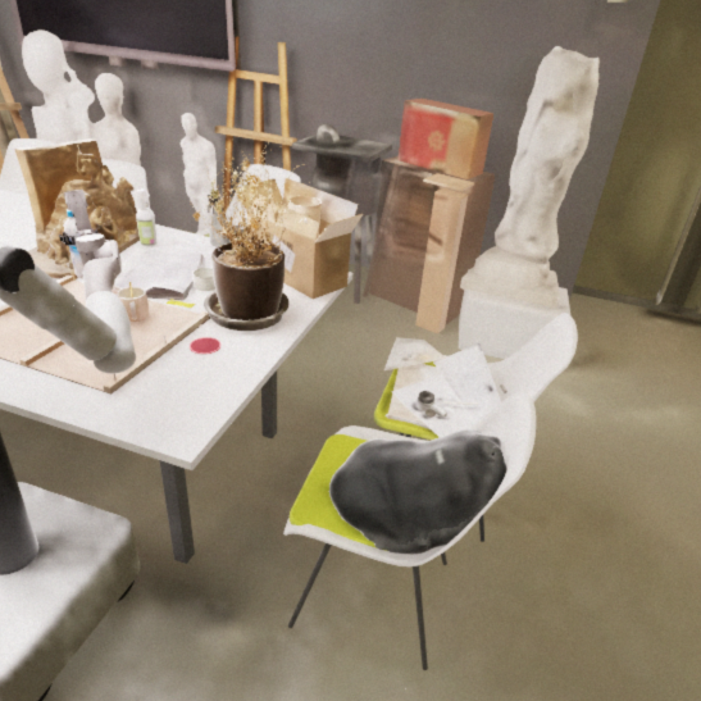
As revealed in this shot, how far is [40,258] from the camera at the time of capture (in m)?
2.099

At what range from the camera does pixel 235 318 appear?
6.044ft

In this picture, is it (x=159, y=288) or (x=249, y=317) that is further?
(x=159, y=288)

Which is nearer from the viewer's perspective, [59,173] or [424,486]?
[424,486]

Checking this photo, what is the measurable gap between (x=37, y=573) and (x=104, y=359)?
72.6cm

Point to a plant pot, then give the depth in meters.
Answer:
(244,265), 1.768 meters

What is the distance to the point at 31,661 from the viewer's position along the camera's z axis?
4.694 feet

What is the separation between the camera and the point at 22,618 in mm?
1468

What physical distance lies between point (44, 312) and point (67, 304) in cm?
4.5

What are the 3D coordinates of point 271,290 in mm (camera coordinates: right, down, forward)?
(-246, -187, 1797)

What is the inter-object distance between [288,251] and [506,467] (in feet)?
3.542

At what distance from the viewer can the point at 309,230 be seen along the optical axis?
1921mm

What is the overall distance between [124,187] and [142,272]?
1.399ft

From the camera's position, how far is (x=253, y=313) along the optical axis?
1.821 meters

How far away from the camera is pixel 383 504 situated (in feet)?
4.800

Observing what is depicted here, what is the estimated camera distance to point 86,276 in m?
1.395

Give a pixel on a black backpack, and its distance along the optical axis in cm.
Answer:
(442, 491), 142.0 cm

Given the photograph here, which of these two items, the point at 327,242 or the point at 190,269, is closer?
the point at 327,242

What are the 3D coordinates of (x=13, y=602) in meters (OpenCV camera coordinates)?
(-0.858, 0.643, 1.502)
